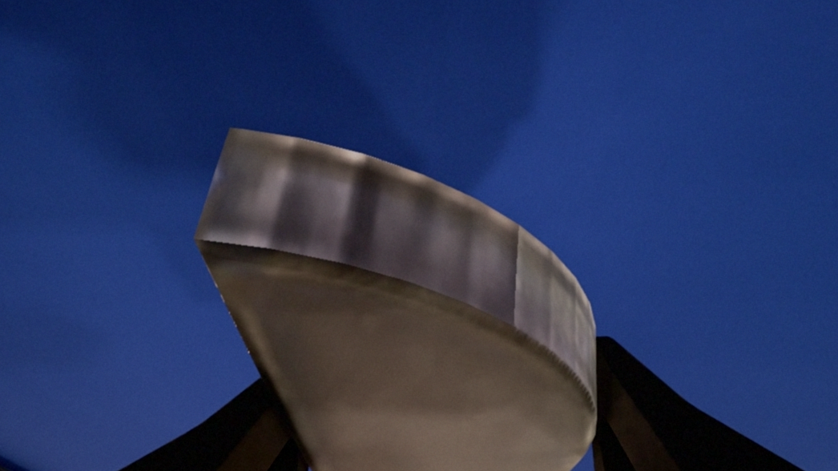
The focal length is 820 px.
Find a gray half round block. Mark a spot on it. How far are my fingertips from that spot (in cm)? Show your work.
Where the fingertips would meet: pixel (450, 373), depth ≈ 14.5 cm
Gray half round block: pixel (429, 388), depth ≈ 11.4 cm
Ahead = object depth - fingertip depth = 11.4 - 14.5 = -3.1 cm
Right of the fingertips ≈ -0.2 cm
Down from the fingertips ≈ -0.1 cm
Total distance = √(ahead² + right² + down²) = √((-3.1)² + (-0.2)² + (-0.1)²) = 3.1 cm
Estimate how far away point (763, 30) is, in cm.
14.4
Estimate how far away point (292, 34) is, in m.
0.146
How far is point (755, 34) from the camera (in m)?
0.144
